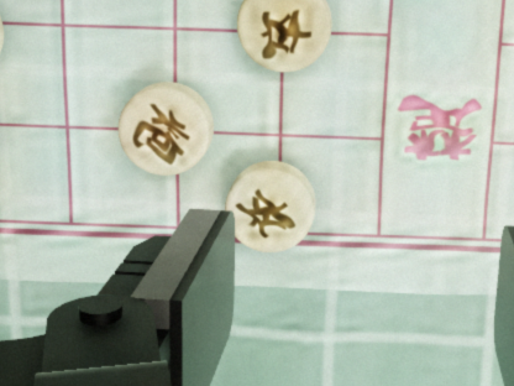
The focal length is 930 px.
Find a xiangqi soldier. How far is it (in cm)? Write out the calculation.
Location: (266, 27)
Endpoints: (237, 24), (332, 24)
Apparent size = 332 − 237 = 95 px
Actual size ≈ 2.5 cm
Depth = focal length × actual size / apparent size = 930 × 2.5 / 95 = 24.5 cm
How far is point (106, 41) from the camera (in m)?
0.259
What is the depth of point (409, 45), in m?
0.259
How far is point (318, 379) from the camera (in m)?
0.286
